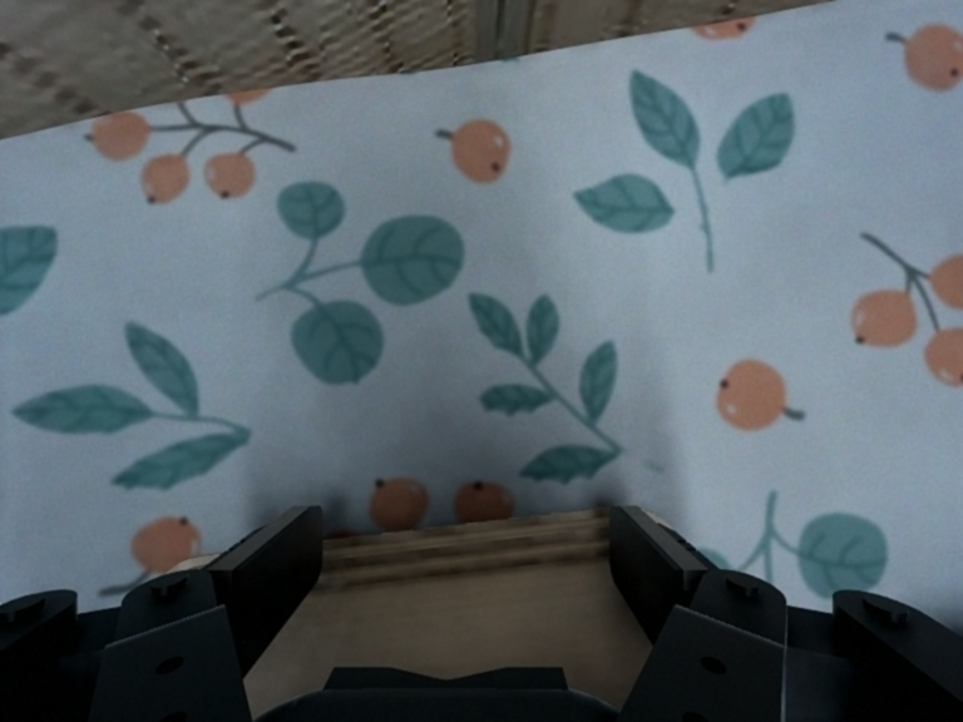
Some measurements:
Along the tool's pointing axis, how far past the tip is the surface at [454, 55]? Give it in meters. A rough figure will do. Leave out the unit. 0.24
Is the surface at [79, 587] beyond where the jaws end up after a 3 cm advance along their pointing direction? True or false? false
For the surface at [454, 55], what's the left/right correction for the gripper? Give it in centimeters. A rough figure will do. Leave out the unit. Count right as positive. -2
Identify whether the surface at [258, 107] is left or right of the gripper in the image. left
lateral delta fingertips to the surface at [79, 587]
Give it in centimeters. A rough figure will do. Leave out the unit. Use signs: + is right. -13
